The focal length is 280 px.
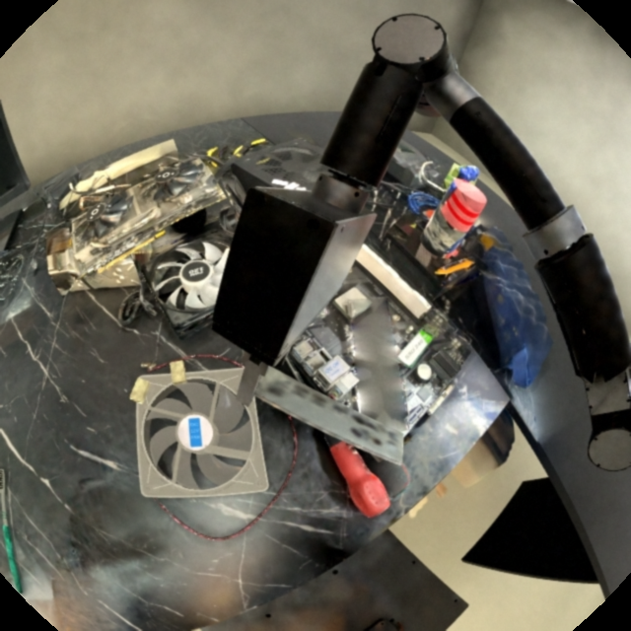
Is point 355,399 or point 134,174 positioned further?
point 134,174

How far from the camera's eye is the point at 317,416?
245 mm

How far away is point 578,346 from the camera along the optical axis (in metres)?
0.130

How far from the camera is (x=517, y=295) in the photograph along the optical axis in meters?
0.352

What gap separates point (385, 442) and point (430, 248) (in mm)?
275

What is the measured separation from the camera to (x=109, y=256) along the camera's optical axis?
27.3cm

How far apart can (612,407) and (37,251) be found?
2.544 ft

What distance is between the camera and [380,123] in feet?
0.434

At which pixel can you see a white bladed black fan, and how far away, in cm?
(196, 315), 29.1 cm

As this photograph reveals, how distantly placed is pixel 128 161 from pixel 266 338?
1.896 feet

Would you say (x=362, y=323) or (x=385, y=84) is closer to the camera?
(x=385, y=84)

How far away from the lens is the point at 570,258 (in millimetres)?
117

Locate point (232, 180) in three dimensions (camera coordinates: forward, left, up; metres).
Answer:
(0.374, 0.125, 0.201)

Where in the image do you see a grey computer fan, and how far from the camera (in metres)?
(203, 424), 0.230 metres

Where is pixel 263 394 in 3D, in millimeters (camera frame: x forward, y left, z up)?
(245, 47, -72)

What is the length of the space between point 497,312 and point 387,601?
671mm

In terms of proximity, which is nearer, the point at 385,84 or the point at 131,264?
the point at 385,84

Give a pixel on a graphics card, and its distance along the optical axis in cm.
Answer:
(165, 204), 29.3 cm

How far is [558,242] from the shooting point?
121mm

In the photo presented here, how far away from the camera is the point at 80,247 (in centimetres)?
25.1

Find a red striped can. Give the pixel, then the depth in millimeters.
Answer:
(460,197), 298 millimeters
